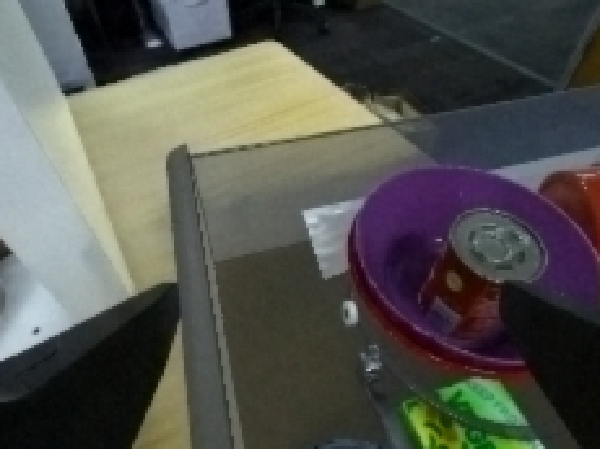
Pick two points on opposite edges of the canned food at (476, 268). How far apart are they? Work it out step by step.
True size ≈ 9.6 cm
Opposite edges: (428, 320), (523, 220)
Apparent size = sqrt((523 - 428)^2 + (320 - 220)^2) = 138 px
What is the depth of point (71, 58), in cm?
68.7
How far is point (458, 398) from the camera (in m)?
0.242
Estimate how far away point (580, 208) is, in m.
0.294
